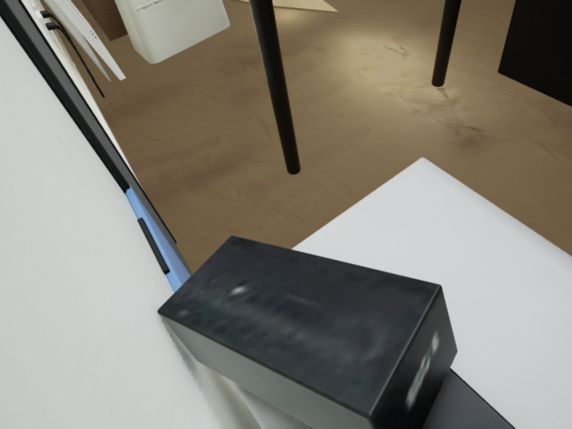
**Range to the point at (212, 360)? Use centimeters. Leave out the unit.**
34.0

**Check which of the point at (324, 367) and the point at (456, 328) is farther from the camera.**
point at (456, 328)

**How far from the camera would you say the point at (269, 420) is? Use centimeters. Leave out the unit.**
35.0

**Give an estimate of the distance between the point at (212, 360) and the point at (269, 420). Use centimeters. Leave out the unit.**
7.0

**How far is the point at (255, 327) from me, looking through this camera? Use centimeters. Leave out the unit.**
28.9

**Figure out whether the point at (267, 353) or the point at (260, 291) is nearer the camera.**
point at (267, 353)

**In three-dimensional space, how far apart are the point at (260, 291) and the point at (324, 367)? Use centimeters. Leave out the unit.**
8.8

